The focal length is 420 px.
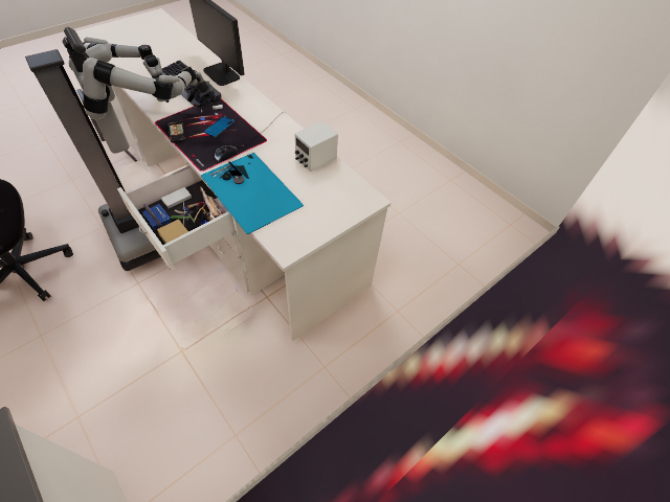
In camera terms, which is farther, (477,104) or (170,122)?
(477,104)

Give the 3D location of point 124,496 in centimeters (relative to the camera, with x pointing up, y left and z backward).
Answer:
(-108.5, 93.2, -187.2)

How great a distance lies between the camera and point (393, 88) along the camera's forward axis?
3444 mm

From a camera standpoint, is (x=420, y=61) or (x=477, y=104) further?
(x=420, y=61)

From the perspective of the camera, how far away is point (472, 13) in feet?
8.488

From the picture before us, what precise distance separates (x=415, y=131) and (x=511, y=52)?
3.456 feet

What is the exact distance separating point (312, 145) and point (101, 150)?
42.21 inches

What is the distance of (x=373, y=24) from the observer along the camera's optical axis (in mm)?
3270

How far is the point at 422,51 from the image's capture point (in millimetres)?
3030

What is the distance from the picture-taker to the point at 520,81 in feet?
8.404

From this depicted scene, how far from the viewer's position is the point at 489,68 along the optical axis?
105.64 inches

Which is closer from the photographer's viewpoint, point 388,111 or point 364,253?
point 364,253

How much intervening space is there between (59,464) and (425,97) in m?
3.067

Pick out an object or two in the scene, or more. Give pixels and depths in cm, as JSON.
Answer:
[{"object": "blue mat", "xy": [254, 198], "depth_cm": 197.4}, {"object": "black mouse mat", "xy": [201, 146], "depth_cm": 217.4}, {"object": "white desk drawer", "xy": [195, 236], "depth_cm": 192.2}, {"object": "black office chair", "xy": [7, 242], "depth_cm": 209.7}, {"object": "desktop monitor", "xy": [220, 28], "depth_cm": 228.5}]

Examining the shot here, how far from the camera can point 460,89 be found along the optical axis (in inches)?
115.62

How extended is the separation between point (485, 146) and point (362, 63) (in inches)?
51.85

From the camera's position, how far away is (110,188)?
2.295 m

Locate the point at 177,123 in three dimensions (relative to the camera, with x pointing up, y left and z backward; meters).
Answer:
(0.679, 0.842, -2.262)
